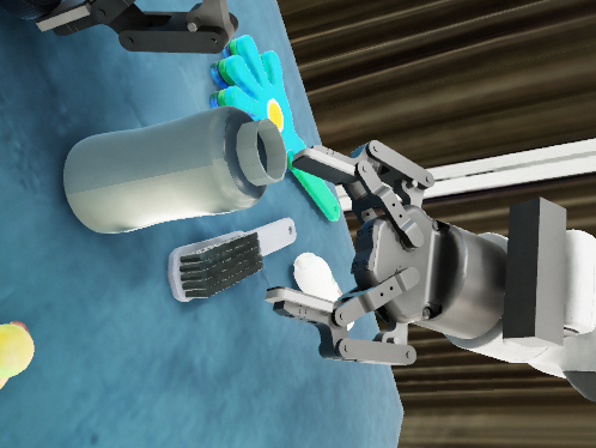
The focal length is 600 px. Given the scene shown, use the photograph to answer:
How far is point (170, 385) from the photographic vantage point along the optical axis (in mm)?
423

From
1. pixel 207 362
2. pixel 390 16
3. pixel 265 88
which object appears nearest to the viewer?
pixel 207 362

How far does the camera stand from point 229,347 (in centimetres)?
49.6

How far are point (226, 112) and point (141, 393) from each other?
0.640ft

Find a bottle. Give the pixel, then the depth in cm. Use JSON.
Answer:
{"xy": [141, 171], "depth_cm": 33.3}

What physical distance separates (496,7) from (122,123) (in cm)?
65.6

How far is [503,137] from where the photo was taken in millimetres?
1050

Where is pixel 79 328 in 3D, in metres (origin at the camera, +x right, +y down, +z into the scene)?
(-0.128, 0.061, 0.356)

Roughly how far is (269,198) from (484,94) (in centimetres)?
54.5

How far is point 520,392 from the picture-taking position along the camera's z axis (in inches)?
44.96

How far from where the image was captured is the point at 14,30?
13.42 inches

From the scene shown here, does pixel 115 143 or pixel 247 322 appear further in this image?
pixel 247 322

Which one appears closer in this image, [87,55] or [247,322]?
[87,55]

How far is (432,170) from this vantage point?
44.61 inches

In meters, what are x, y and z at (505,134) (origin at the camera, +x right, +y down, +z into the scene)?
(0.360, -0.155, 1.044)

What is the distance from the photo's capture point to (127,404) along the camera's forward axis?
38.3cm

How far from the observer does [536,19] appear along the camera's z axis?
0.873 meters

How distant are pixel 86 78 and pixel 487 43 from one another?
699 mm
